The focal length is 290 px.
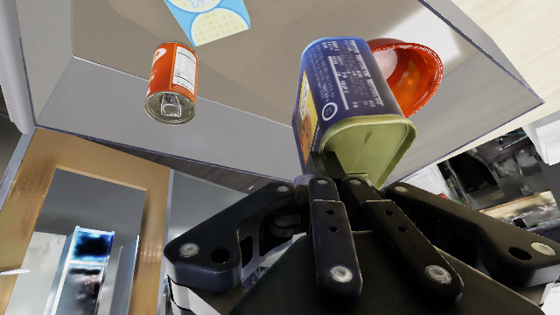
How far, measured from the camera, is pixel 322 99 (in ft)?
0.551

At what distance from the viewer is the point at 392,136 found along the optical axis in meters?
0.163

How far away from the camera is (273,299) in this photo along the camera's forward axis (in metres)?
0.073

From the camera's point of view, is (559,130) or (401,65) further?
(559,130)

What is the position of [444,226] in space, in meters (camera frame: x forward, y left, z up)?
(0.109, -0.063, -0.026)

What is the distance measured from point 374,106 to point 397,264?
96 mm

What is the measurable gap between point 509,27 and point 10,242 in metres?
2.080

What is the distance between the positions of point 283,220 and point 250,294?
0.049m

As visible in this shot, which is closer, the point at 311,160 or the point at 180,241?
the point at 180,241

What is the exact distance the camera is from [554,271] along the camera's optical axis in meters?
0.086

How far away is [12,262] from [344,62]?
194.6 cm

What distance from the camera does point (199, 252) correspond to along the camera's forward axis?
0.085 m

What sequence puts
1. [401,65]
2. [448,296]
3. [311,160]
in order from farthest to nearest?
[401,65] > [311,160] > [448,296]

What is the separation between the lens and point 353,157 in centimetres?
17.8

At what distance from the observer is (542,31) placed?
392mm

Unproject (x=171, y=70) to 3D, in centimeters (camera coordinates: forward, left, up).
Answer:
(31.1, 11.8, 9.5)

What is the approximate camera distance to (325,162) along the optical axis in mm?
152
